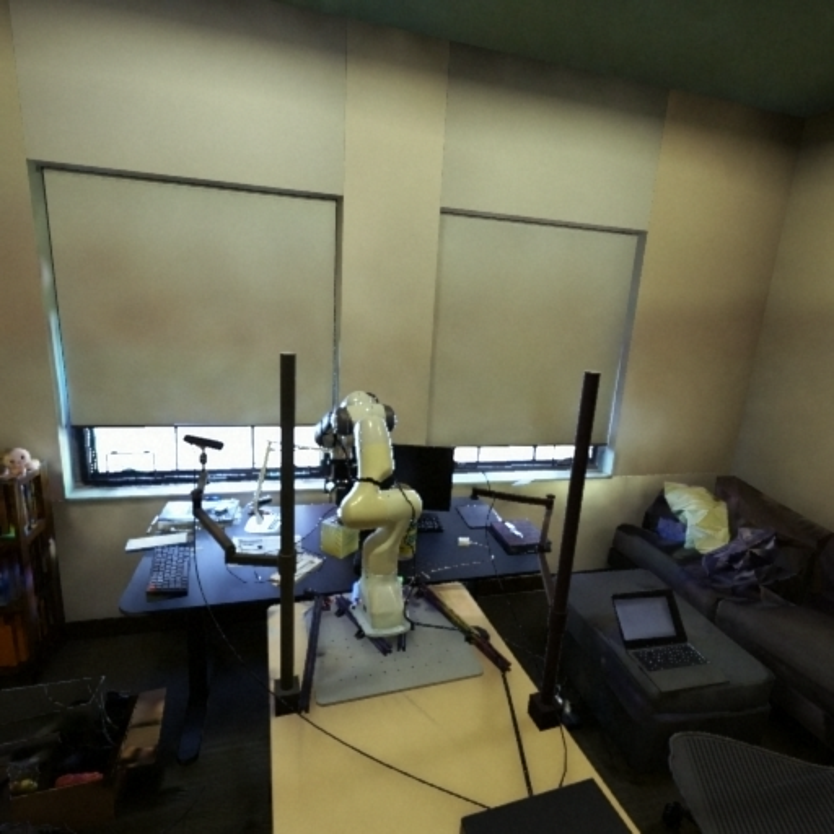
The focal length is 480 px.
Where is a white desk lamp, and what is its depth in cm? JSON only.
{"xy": [251, 525], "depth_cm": 216.7}
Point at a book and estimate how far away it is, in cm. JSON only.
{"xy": [512, 544], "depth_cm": 205.5}
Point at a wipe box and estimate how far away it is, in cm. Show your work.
Position in the image: (337, 536)
Opposite edges: (321, 537), (357, 537)
Size in the image = 357 - 321 = 36 px
Actual size ~ 15.1 cm
Distance = focal length * actual size / size in the image = 480 * 15.1 / 36 = 201.3 cm
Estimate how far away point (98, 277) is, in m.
2.151
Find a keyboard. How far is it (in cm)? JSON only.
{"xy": [165, 580], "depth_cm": 164.9}
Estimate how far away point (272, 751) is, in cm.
106.1
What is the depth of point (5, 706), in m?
1.718
